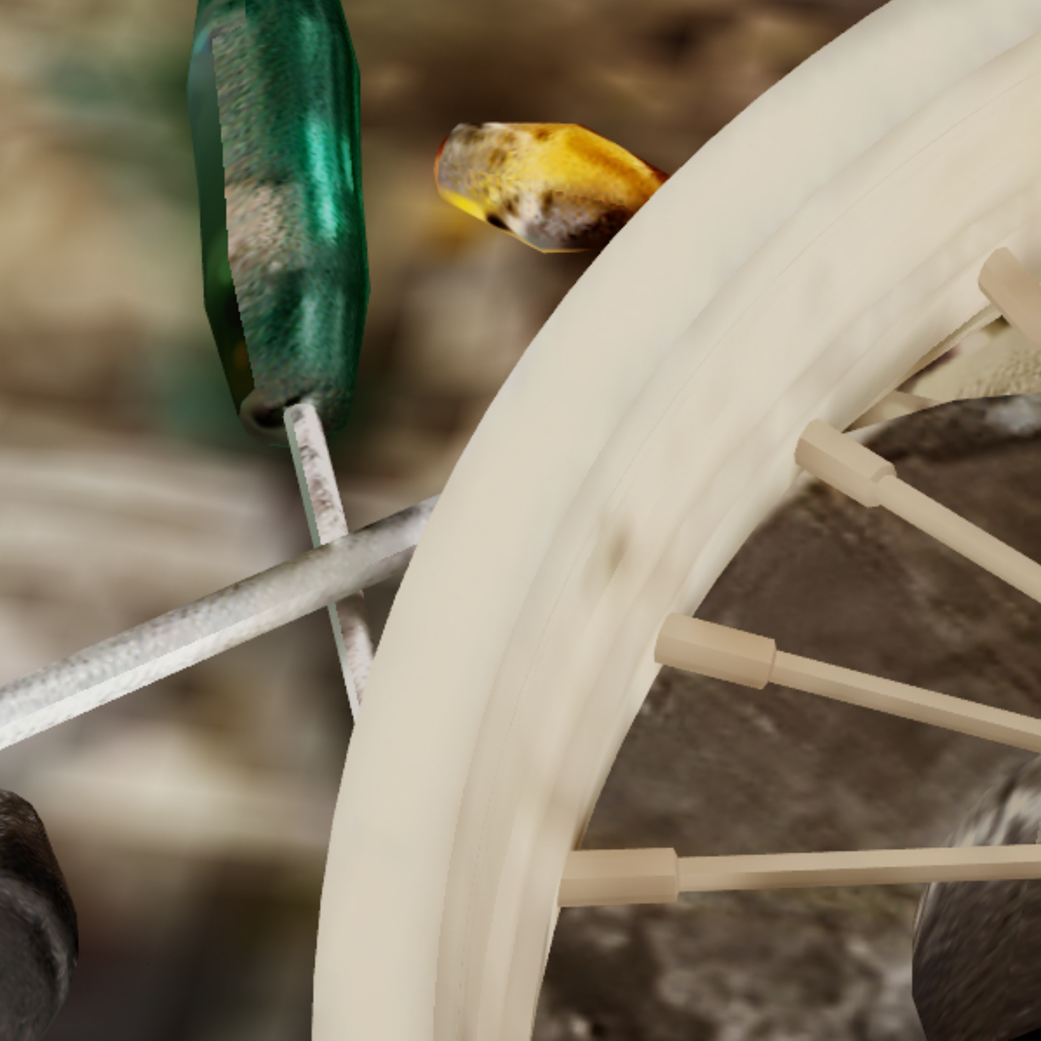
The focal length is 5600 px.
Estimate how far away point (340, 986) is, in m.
0.528
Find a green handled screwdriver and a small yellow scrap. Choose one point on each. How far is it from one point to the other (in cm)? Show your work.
Green handled screwdriver: pixel (296, 117), depth ≈ 81.2 cm
Small yellow scrap: pixel (519, 171), depth ≈ 81.4 cm
Gap in the image plane ≈ 3.3 cm
Depth gap = 81.4 - 81.2 = 0.2 cm
Distance = √(gap in the image plane² + depth gap²) = √(3.3² + 0.2²) = 3.3 cm
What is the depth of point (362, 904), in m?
0.537
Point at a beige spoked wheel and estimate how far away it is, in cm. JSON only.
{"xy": [509, 660], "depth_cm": 57.0}
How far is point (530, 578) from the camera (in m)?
0.578
